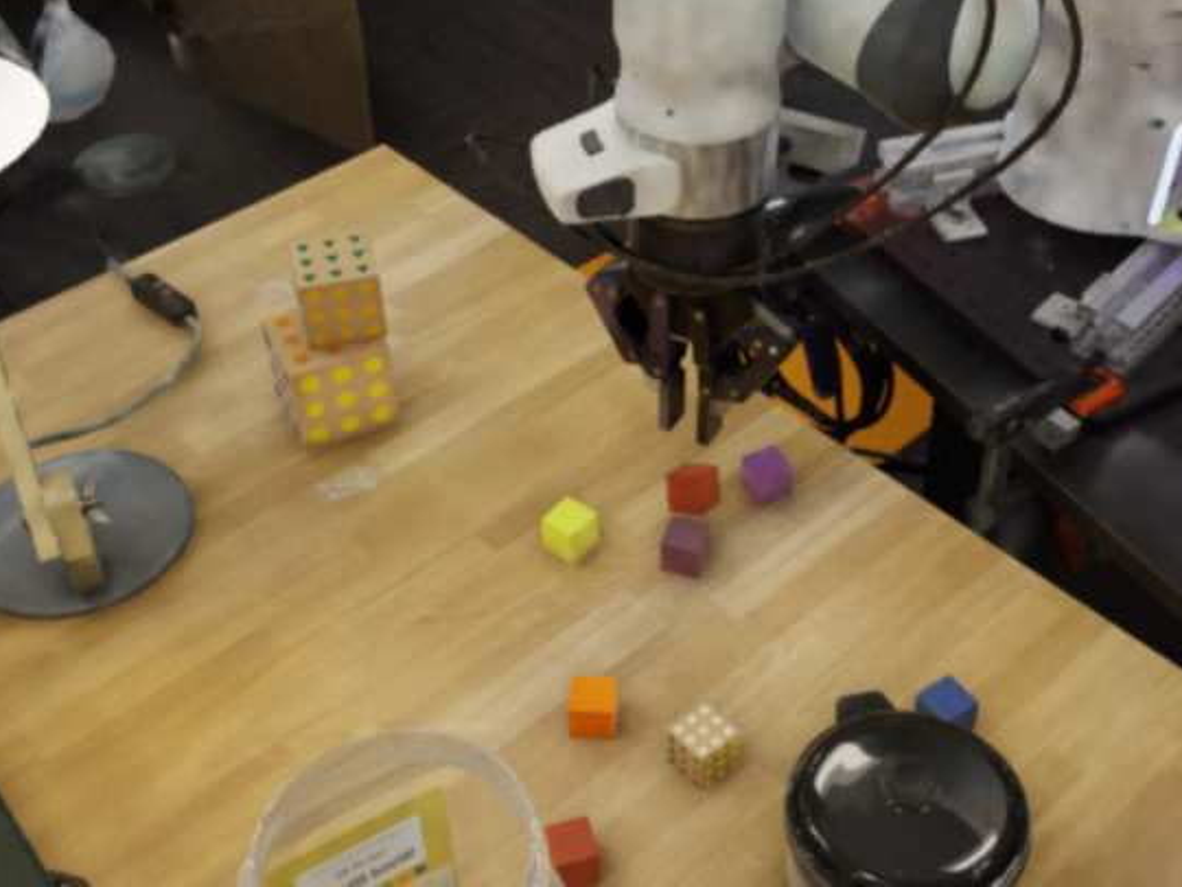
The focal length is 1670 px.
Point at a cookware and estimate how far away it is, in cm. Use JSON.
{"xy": [920, 807], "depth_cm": 83.1}
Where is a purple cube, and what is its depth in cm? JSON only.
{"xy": [767, 465], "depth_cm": 109.6}
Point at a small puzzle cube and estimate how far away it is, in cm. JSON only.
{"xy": [710, 734], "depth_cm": 92.4}
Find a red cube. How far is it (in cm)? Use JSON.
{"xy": [688, 482], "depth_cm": 105.4}
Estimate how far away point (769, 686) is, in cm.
98.6
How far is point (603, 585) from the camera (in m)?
1.05
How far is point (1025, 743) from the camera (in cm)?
95.2
